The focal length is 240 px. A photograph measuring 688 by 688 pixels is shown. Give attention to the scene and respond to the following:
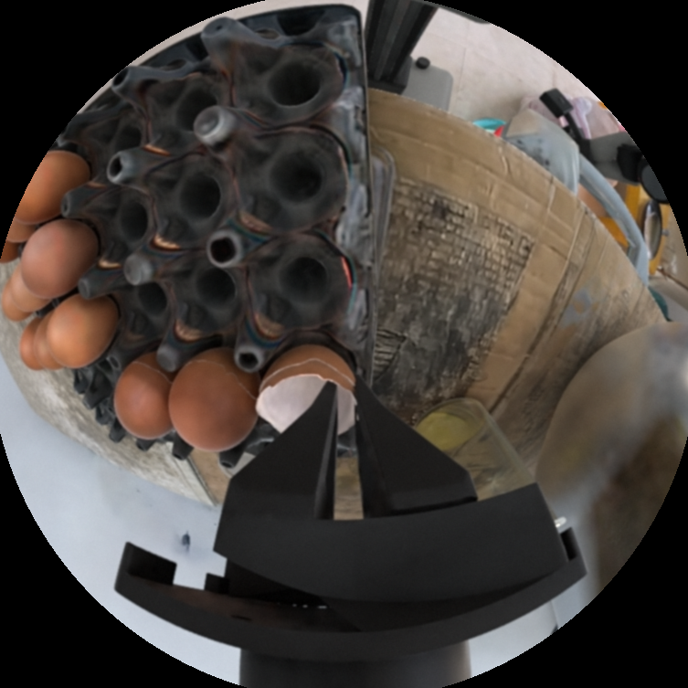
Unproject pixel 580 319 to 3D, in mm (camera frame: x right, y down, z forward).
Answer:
(224, -24, 154)

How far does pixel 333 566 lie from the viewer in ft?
0.098

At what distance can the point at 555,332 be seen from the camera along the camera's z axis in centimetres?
16.2

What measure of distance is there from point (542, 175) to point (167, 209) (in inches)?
8.58

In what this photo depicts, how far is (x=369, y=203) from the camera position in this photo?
84 millimetres

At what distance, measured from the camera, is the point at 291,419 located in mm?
116

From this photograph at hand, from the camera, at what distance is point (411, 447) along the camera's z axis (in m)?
0.054

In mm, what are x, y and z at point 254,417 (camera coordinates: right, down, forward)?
(-40, 32, 100)

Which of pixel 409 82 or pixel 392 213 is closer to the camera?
pixel 392 213

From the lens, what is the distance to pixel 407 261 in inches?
5.32

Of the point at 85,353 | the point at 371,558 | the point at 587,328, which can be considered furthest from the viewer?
the point at 587,328

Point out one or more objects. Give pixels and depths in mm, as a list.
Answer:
- egg (89,330): 77 mm

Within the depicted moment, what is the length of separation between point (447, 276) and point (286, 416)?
124mm

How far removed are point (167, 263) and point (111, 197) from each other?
6.0 cm

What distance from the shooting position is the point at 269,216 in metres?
0.084

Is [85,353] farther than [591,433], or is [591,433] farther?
[591,433]

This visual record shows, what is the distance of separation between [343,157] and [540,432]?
0.380 m

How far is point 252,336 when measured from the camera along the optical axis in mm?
94
